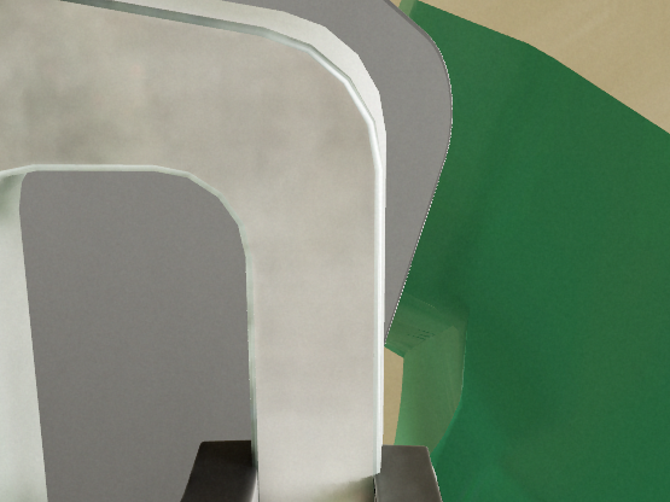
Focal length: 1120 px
which farther the point at (51, 159) or the point at (80, 395): the point at (80, 395)
the point at (80, 395) to the point at (191, 478) dist: 34 centimetres
farthest of the point at (34, 51) and the point at (89, 252): the point at (89, 252)
